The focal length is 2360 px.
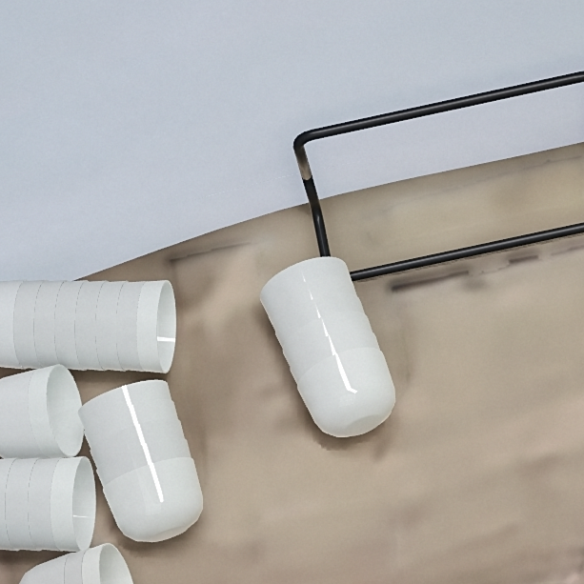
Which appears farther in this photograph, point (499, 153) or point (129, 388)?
point (499, 153)

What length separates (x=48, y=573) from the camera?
1.100 m

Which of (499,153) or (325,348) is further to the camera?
(499,153)

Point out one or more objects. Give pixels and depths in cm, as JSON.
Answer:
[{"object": "white cylindrical container", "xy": [359, 403], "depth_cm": 111.6}, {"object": "nested white cup", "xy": [90, 298], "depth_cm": 115.3}, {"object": "black wire stand", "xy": [406, 264], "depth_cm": 118.0}]

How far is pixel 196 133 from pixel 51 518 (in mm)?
194

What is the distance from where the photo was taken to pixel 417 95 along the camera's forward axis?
1.133 metres

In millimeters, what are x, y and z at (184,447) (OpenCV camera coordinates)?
(-51, 74, 1128)

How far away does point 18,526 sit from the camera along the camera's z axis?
3.659 ft

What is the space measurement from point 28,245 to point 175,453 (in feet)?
0.430

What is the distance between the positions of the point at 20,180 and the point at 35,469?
5.40 inches

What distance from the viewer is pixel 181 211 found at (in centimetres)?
118.2

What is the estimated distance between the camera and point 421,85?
1.125 m

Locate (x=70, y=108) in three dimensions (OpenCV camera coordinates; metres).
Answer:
(-0.100, -0.083, 1.071)

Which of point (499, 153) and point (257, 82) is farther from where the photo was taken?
point (499, 153)

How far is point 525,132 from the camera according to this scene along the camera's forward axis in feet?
3.877

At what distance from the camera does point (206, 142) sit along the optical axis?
1.131 meters

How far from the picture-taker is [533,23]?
43.00 inches

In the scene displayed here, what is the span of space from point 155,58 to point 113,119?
0.046 meters
